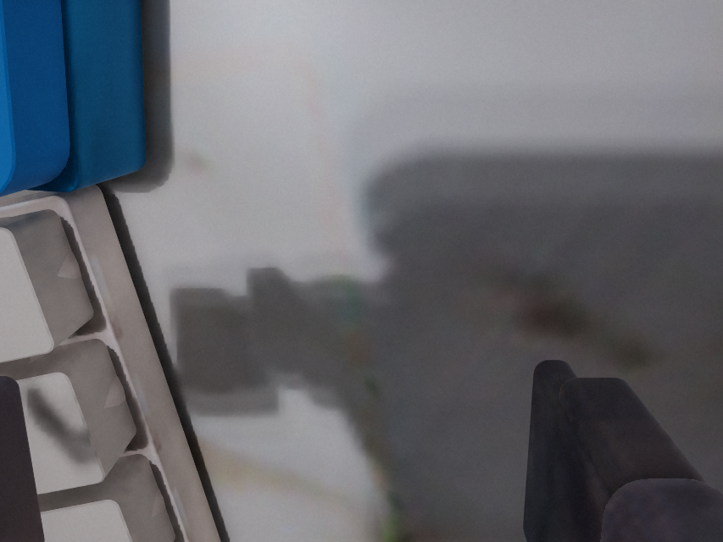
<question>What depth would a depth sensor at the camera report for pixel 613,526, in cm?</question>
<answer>4.5 cm</answer>
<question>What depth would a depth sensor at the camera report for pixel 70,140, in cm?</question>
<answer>13.1 cm</answer>
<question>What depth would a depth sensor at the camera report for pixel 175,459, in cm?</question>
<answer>17.9 cm</answer>
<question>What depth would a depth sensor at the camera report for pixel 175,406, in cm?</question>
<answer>18.5 cm</answer>
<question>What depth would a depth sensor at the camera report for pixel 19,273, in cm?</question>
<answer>13.5 cm</answer>
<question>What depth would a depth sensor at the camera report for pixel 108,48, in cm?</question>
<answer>14.3 cm</answer>
